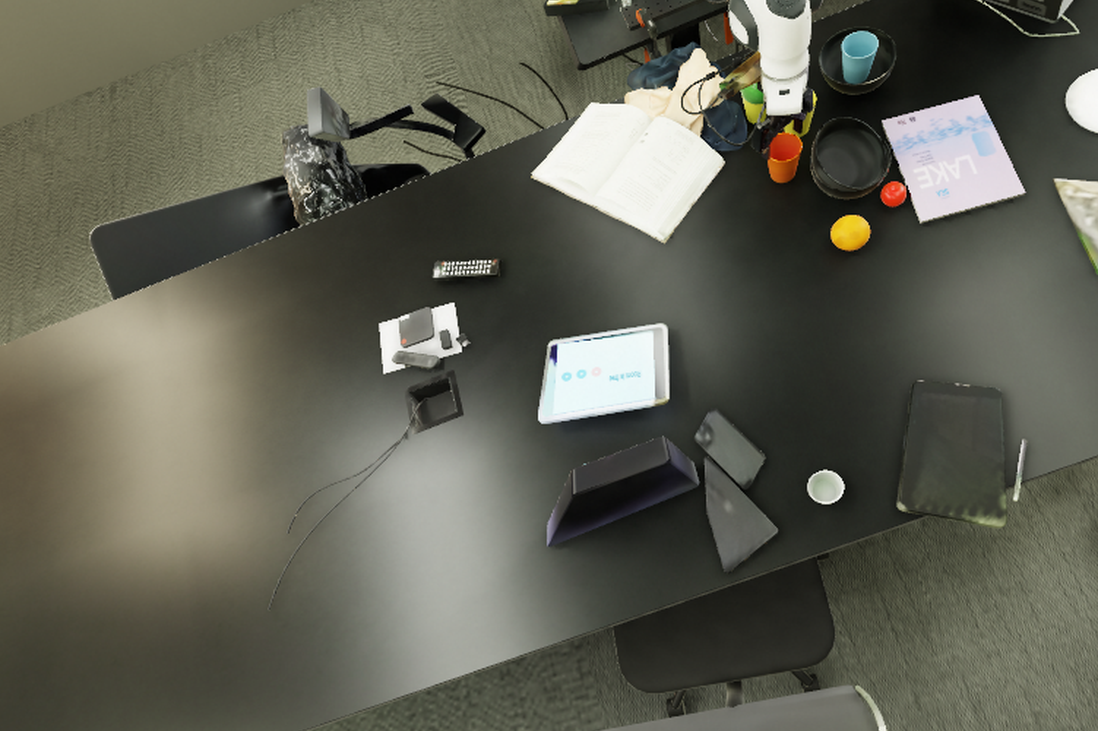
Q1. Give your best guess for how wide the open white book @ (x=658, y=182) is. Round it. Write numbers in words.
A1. twenty-five centimetres

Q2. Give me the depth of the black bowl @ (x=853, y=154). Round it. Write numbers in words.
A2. one hundred fifty-six centimetres

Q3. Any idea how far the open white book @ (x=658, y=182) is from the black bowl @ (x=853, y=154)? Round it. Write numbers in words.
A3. forty-three centimetres

